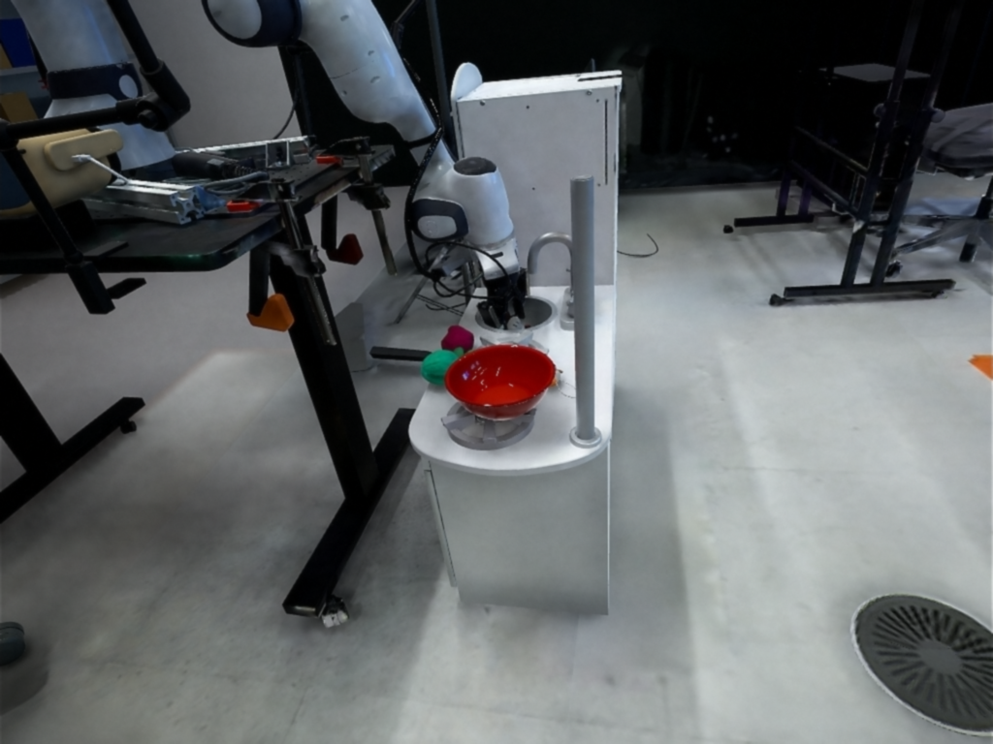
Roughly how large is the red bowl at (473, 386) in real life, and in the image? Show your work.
Physical size ~ 15.2 cm
Edge pixels: (444, 382), (551, 382)
Size in the image = 551 - 444 = 107 px
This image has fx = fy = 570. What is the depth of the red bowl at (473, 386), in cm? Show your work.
Distance from the camera = focal length * physical size / size in the image = 570 * 15.2 / 107 = 81.0 cm
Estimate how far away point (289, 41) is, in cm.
77.9
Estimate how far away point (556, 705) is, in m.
0.91
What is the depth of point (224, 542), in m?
1.28
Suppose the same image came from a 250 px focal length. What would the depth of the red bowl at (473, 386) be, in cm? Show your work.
Distance from the camera = focal length * physical size / size in the image = 250 * 15.2 / 107 = 35.5 cm
